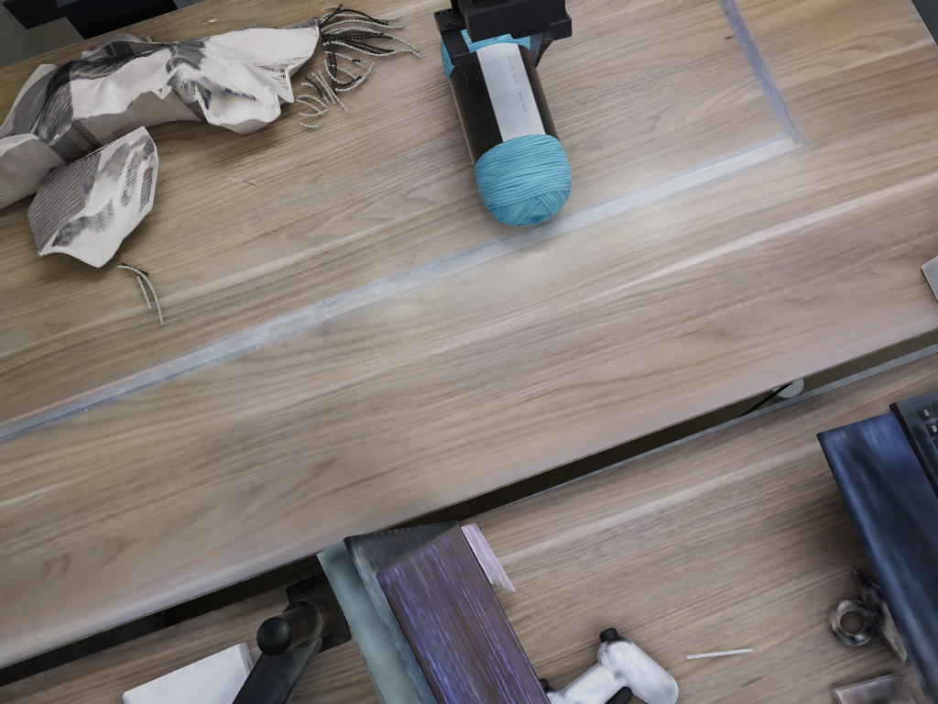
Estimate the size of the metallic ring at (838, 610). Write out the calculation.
Physical size ≈ 5.1 cm
Edge pixels: (836, 638), (867, 606)
Apparent size = sqrt((867 - 836)^2 + (638 - 606)^2) = 45 px
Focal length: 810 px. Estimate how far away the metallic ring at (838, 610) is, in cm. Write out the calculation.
Distance = focal length * physical size / apparent size = 810 * 5.1 / 45 = 91.8 cm
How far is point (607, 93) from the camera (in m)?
1.016
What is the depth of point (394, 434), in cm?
92.3
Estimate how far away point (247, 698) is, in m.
0.837
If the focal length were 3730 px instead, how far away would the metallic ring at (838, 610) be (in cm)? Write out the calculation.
Distance = focal length * physical size / apparent size = 3730 * 5.1 / 45 = 422.7 cm
